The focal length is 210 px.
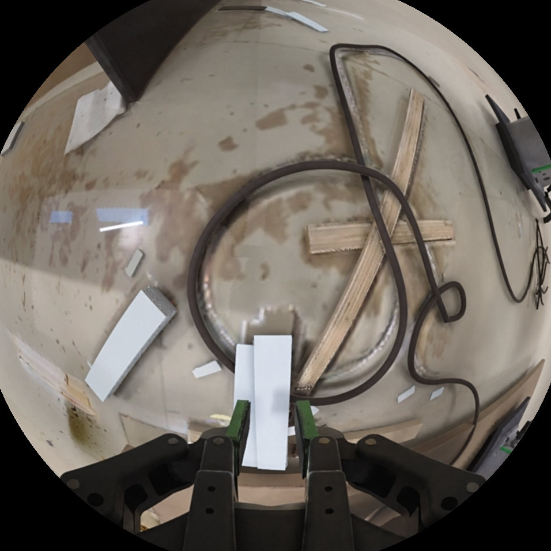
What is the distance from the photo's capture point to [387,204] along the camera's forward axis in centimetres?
14.7

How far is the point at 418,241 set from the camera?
150 millimetres

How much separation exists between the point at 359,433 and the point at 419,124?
0.344 m

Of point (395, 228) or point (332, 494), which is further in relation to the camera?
point (395, 228)

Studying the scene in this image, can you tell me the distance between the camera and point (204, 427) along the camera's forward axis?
0.146m

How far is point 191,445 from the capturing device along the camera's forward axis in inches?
2.48

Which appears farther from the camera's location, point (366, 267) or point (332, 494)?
point (366, 267)

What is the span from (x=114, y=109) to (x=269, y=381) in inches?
12.39

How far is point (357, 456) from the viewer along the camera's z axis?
0.055 meters

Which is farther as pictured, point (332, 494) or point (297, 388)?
point (297, 388)

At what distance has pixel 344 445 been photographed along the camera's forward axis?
0.211 ft

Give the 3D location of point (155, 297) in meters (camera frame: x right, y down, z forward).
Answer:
(-0.088, 0.016, 0.133)

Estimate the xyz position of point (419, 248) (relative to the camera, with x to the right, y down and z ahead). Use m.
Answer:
(0.129, -0.024, 0.152)

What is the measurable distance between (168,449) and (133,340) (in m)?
0.100

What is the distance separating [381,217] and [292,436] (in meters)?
0.210

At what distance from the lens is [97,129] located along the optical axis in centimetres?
12.5

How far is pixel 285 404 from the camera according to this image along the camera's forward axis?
5.29 inches

